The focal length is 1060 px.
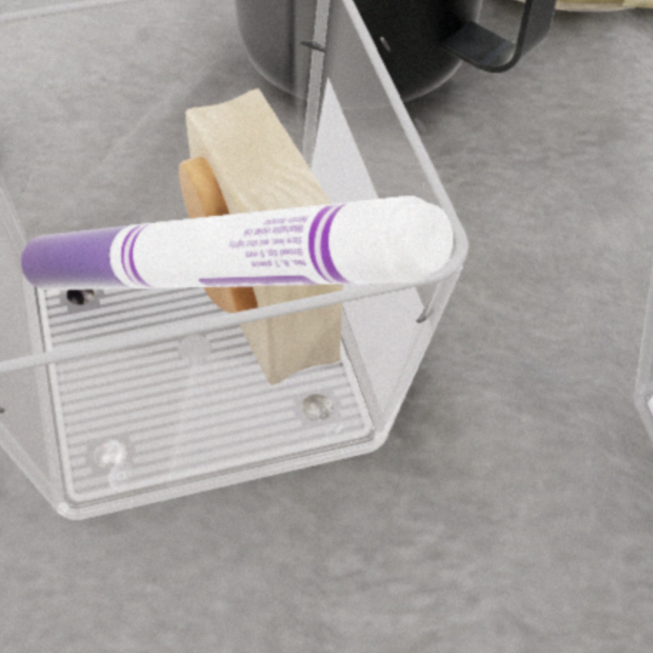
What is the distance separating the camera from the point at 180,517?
248mm

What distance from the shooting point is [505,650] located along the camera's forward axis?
0.227m

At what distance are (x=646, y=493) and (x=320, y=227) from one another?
0.378 feet

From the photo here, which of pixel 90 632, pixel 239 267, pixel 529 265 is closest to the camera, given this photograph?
pixel 239 267

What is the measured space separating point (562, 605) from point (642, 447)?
0.051 m

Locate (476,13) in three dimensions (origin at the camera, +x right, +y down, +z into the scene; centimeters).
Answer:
(4.5, -9.4, 32.3)

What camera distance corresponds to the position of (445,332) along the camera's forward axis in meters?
0.284

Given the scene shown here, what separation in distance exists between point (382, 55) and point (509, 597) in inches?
6.22

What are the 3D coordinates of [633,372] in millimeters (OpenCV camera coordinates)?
(80, 12, 279)

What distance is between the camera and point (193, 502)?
251 millimetres

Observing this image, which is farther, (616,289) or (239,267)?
(616,289)

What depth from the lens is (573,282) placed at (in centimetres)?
29.5

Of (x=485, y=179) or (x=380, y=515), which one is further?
(x=485, y=179)

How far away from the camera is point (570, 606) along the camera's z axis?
0.235 meters

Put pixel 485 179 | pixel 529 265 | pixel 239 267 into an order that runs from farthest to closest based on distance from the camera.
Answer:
pixel 485 179 → pixel 529 265 → pixel 239 267

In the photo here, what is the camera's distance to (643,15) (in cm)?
37.3

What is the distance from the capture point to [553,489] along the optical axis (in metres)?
0.249

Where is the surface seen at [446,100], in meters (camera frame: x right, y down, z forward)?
(0.039, -0.073, 0.344)

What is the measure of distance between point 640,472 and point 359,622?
78mm

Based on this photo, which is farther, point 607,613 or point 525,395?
point 525,395

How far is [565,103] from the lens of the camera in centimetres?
34.7

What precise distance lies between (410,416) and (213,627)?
0.072 m

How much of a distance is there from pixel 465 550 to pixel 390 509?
21mm
